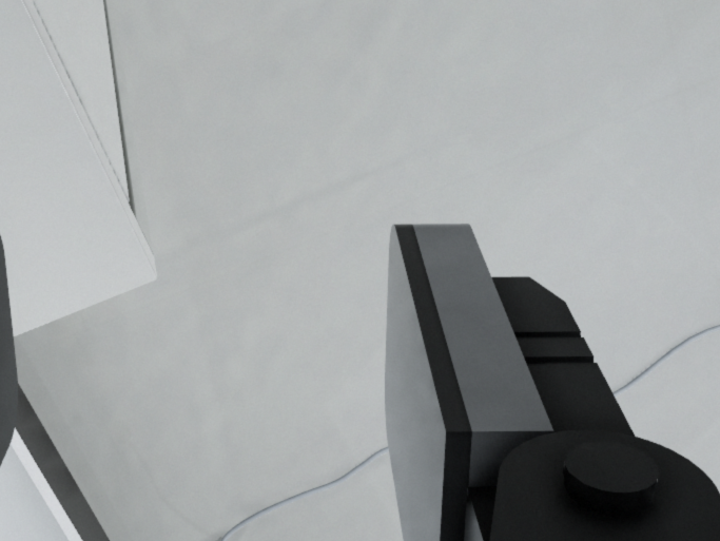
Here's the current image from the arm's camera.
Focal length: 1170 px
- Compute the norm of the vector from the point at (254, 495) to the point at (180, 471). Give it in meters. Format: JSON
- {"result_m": 0.10}
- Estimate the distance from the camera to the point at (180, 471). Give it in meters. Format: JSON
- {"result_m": 1.40}
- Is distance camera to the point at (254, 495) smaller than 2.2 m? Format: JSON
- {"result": true}
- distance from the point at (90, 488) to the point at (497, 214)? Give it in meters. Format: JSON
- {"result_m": 0.57}
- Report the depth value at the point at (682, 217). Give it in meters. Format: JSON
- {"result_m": 1.39}
